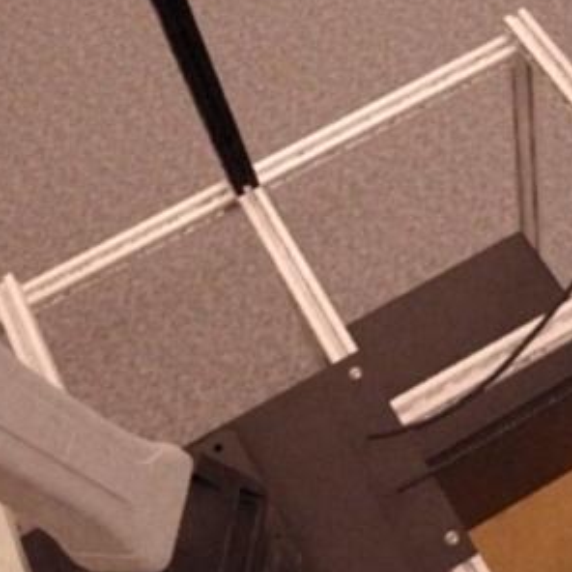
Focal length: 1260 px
**Question:** Can you measure the surface at (142,256) to the surface at (153,151)? Measure in metres. Tell me briefly.
**Answer:** roughly 0.825 m

**Question:** Estimate the true distance between the surface at (470,549) and the surface at (387,428). Measure in metres. Tell me briefly.
**Answer:** Looks like 0.098 m.

**Question:** How far is the surface at (49,238) from where the picture was taken? Measure in metres. Tell me briefly.
**Answer:** 1.753 m.

**Question:** For this image, determine the depth of the surface at (153,151). Measure in metres. Tell me briefly.
**Answer:** It's 1.788 m away.

**Question:** How far back from the lens is the surface at (470,549)? Measure in metres. Tell me briefly.
**Answer:** That's 0.795 m.

